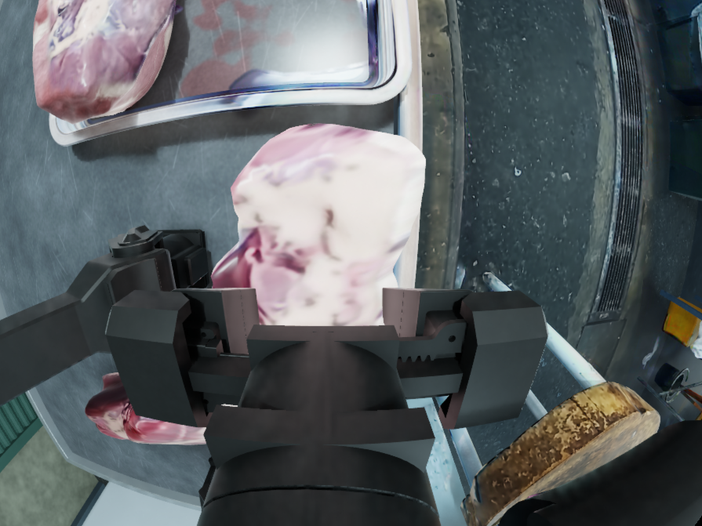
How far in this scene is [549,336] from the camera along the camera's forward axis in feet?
2.347

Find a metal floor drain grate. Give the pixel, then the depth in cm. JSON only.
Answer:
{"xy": [620, 250], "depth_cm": 117.5}

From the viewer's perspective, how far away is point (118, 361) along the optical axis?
0.098 metres

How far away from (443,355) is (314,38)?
29.7 centimetres

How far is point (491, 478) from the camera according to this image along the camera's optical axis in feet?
1.519

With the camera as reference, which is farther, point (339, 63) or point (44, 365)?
point (339, 63)

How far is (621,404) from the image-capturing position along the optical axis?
0.388 m

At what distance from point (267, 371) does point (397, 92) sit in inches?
9.17

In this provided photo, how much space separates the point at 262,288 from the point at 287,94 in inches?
6.45

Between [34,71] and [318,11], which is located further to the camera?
[318,11]

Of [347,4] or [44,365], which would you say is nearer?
[44,365]

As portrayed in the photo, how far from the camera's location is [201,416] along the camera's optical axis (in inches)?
4.47

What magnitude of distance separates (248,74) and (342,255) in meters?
0.223

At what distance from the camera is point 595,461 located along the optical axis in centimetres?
38.4

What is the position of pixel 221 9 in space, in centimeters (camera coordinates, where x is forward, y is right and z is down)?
(23.1, -13.2, -26.8)

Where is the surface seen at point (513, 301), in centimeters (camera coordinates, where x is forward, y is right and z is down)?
(11.7, 6.7, 1.6)

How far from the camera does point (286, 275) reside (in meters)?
0.170

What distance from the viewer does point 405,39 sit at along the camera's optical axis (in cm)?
21.4
